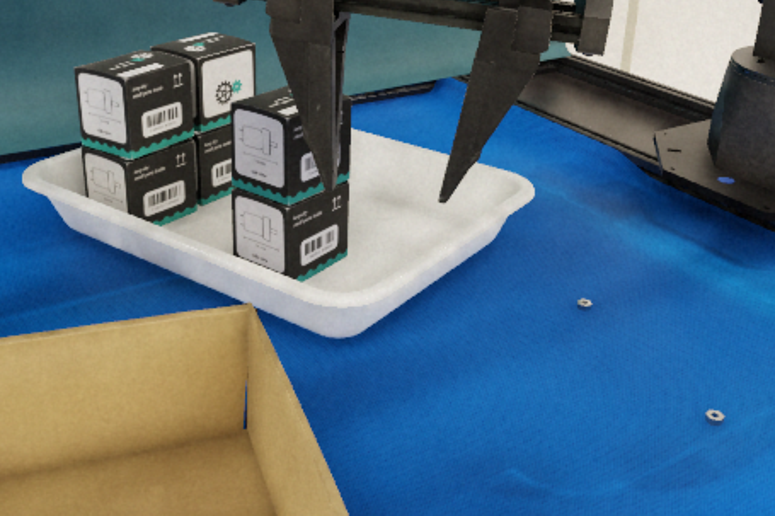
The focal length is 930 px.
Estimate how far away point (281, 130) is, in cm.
53.1
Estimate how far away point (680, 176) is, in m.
0.66
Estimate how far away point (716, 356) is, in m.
0.52
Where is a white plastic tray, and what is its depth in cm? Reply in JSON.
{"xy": [419, 246], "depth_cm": 62.8}
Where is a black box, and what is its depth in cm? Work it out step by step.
Position in the image: (133, 97)
Edge pixels: (78, 110), (192, 98)
Size in the image = sqrt((192 - 78)**2 + (110 - 98)**2) = 115 px
Real size ~ 7.4 cm
Distance from the camera = focal length * real size / size in the image = 930 * 7.4 / 115 = 59.8 cm
